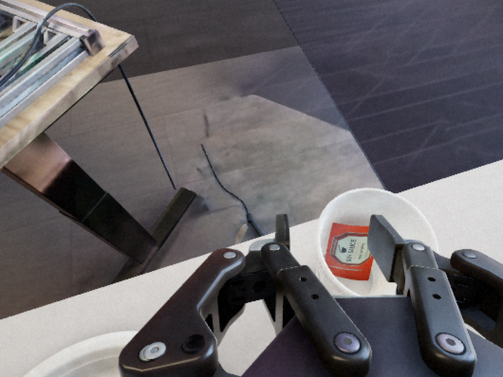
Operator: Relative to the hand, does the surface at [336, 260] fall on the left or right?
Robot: Right
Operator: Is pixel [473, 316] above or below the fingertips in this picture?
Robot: Below
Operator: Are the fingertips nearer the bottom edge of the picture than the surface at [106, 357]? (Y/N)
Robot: N
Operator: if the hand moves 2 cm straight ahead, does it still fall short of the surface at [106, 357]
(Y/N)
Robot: Y
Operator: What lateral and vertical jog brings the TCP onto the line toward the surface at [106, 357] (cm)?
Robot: Left 17.9 cm; down 14.1 cm
